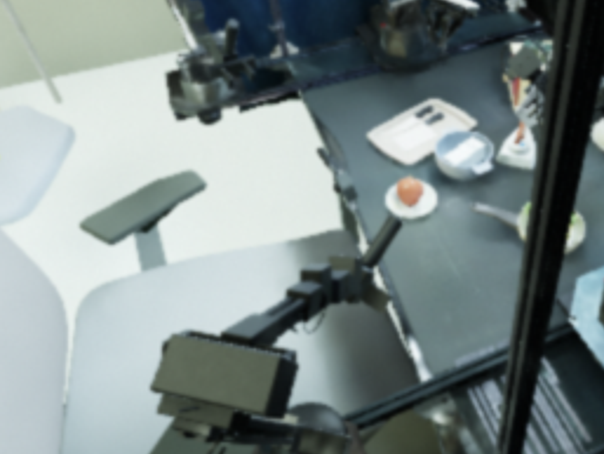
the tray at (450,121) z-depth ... 1222mm.
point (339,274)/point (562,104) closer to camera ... Point (562,104).
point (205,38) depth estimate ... 1196mm.
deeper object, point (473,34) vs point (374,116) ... Point (473,34).
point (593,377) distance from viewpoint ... 776mm.
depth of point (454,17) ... 1131mm.
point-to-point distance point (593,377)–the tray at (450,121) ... 646mm.
